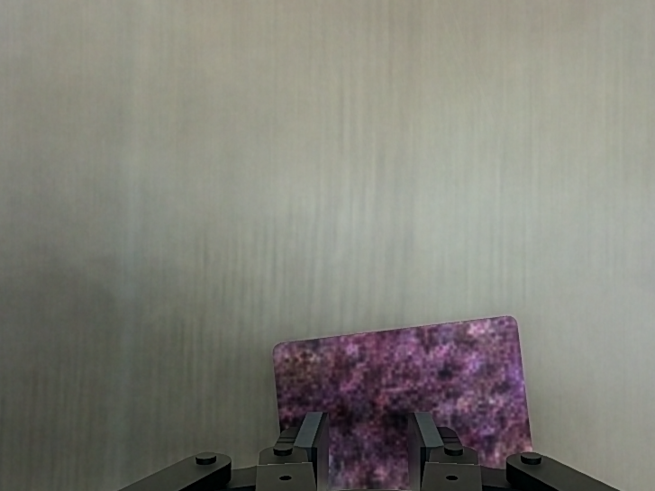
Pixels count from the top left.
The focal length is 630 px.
how far between the point at column 253, row 307 and the point at column 615, row 150
(Unit: inches) Digits only.
5.3
Hey, which is nearer the camera, the point at column 615, row 150 or the point at column 525, row 475?
point at column 525, row 475
What distance is there between the point at column 552, row 391 and the point at column 621, row 368 in inches? Digits only.
1.0
what is distance between the point at column 525, row 475 and the point at column 507, row 413
(Unit: inches) Digits only.
2.7
